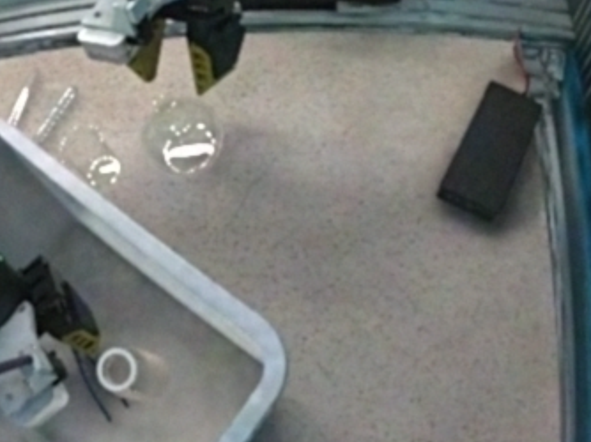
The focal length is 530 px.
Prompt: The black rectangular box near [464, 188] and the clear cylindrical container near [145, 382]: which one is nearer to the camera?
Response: the clear cylindrical container

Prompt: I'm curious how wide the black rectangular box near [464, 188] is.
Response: 0.06 m

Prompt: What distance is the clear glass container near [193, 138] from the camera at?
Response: 0.48 m

